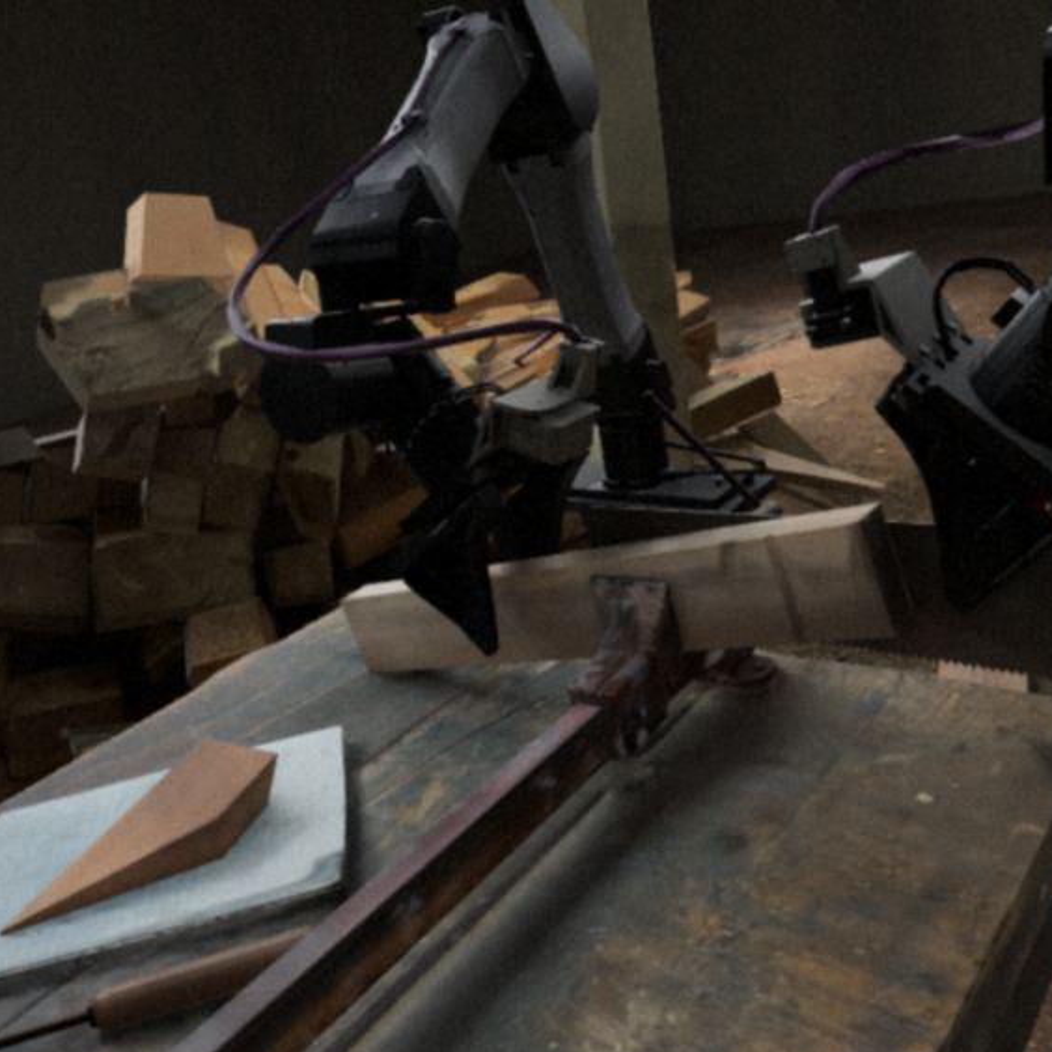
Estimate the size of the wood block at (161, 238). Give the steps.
Physical size ≈ 10.3 cm
Edge pixels: (126, 237), (221, 241)
Size in pixels = √((221 − 126)² + (241 − 237)²) = 95 px
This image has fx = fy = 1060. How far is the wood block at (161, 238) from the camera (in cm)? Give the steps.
Distance from the camera = focal length × physical size ÷ size in pixels = 1060 × 10.3 ÷ 95 = 114.9 cm
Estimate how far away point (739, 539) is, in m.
0.559
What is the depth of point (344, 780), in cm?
65.6
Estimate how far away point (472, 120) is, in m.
0.713
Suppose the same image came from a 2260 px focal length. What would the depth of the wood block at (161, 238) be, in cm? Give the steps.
Distance from the camera = focal length × physical size ÷ size in pixels = 2260 × 10.3 ÷ 95 = 245.0 cm
